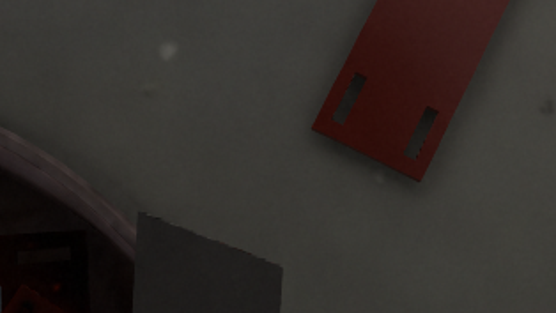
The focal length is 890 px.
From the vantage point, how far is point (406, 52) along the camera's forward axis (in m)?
0.212

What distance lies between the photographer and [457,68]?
0.692 feet

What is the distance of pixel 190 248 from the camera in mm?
92

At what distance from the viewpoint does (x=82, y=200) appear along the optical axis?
170 mm

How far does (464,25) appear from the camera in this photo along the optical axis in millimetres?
213

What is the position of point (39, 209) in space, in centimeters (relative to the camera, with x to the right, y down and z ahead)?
(-5.4, 1.2, 19.9)

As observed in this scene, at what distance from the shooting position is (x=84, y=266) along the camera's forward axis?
0.194m

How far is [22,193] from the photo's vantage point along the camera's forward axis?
0.656 ft

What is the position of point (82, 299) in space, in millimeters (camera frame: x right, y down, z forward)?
(-43, 31, 192)

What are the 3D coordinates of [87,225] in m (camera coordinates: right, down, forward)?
(-0.043, 0.016, 0.197)

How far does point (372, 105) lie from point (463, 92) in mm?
21

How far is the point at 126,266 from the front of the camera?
197mm

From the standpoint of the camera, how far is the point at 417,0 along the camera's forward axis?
214 millimetres

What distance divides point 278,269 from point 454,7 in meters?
0.137

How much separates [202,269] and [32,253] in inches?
4.56
